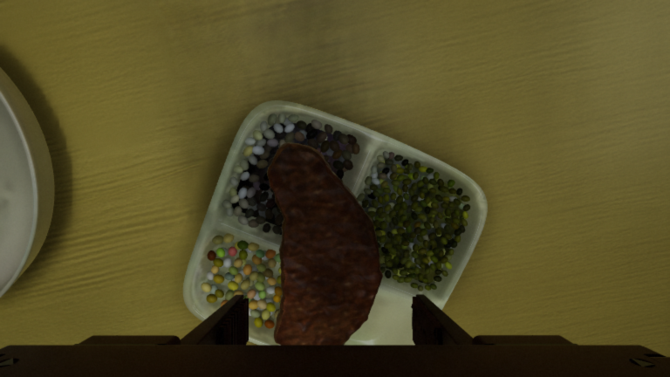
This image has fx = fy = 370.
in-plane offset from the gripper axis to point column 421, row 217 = right 0.057m, up 0.045m
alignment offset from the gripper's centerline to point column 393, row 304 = right 0.043m, down 0.018m
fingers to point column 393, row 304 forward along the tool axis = 0.085m
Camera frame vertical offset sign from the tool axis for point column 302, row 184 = up
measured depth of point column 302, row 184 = 0.210m
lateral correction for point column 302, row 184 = left
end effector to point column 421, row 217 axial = 0.055m
